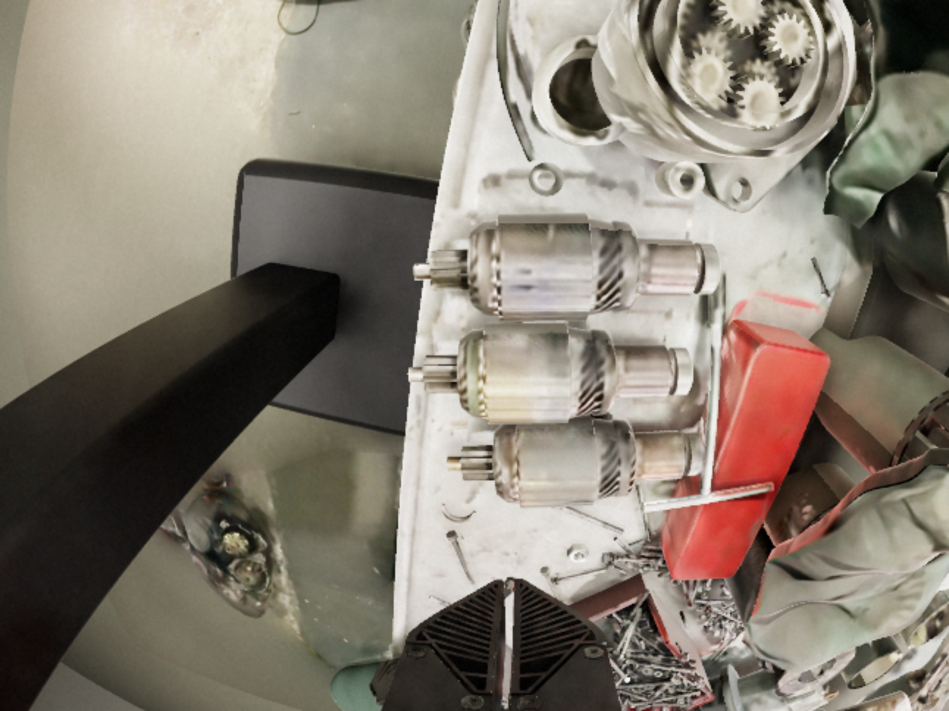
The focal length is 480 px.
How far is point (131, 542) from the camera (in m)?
0.353
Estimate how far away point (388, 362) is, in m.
0.992
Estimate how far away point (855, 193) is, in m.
0.200
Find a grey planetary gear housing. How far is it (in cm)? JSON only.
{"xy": [748, 85], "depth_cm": 12.7}
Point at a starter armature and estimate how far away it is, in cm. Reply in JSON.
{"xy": [501, 385], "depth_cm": 24.7}
